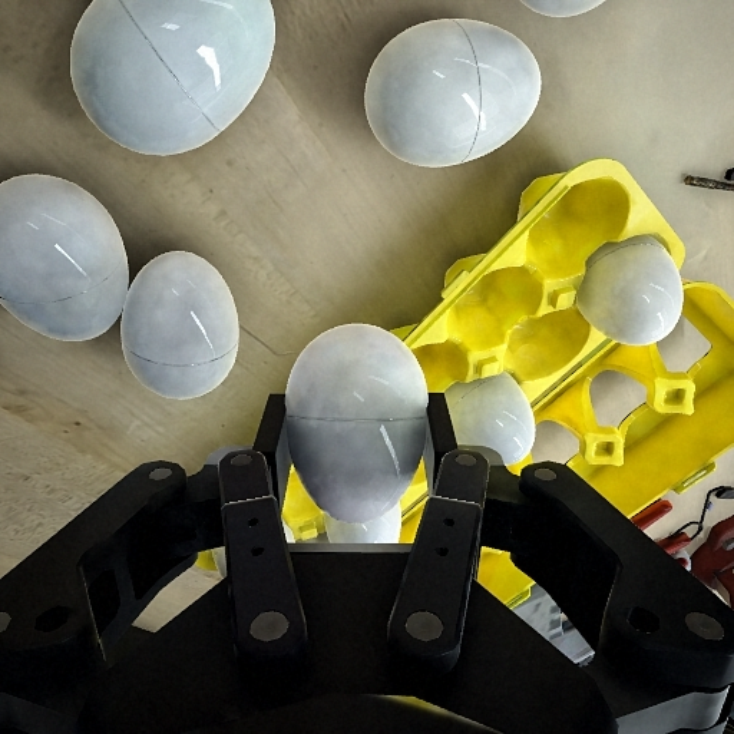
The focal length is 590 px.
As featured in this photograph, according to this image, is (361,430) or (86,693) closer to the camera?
(86,693)

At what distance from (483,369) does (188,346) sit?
0.138 metres

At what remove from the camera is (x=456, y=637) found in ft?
0.308

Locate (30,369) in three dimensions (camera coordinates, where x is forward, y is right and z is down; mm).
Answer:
(256, -146, 1)

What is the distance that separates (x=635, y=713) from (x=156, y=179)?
211 mm

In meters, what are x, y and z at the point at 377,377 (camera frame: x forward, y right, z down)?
(0.166, 0.003, 0.003)

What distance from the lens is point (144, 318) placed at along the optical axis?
0.213 metres

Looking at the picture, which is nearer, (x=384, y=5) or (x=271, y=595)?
(x=271, y=595)

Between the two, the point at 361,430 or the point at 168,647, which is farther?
the point at 361,430

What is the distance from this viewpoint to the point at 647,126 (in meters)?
0.258

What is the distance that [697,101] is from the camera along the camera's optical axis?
10.07 inches

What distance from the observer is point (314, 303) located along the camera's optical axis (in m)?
0.273

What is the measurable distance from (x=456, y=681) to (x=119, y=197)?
0.197 metres

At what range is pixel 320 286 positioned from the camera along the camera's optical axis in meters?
0.268

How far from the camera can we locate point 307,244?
0.251 metres

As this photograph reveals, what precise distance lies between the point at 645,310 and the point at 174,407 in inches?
8.78

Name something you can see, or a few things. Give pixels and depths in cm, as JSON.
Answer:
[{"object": "red-handled pliers", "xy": [647, 519], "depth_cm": 52.0}, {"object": "white egg", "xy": [425, 102], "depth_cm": 18.0}]

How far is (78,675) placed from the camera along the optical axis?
101 millimetres
